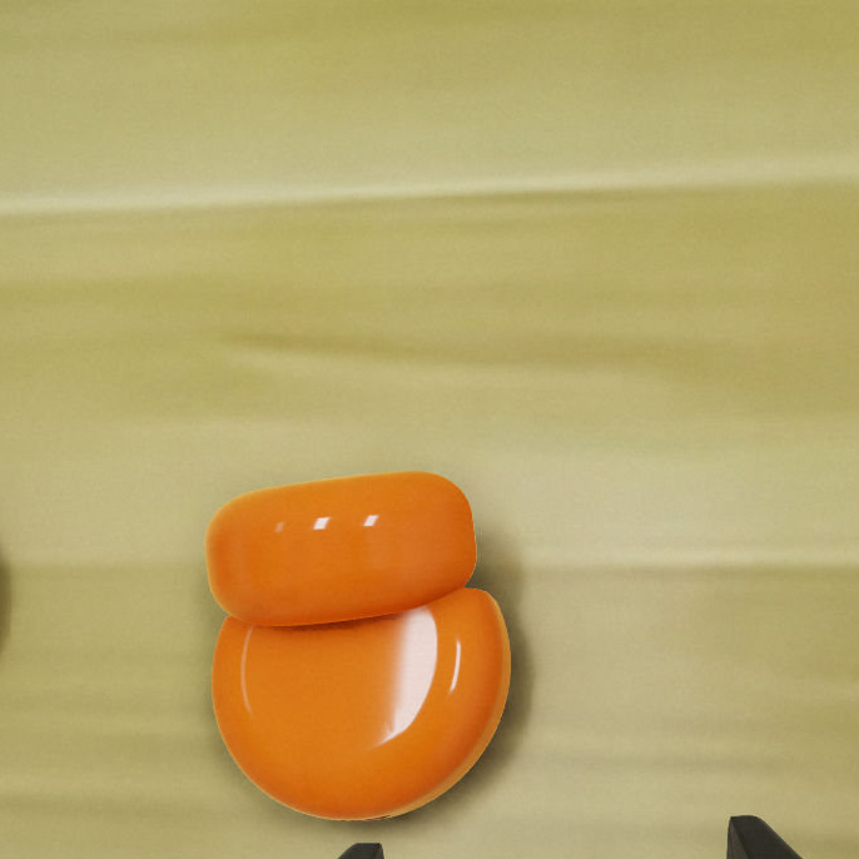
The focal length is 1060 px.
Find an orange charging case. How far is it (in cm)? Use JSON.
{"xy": [329, 582], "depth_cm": 15.9}
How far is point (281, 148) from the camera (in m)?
0.24
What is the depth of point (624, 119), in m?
0.23
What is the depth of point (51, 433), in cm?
21.9
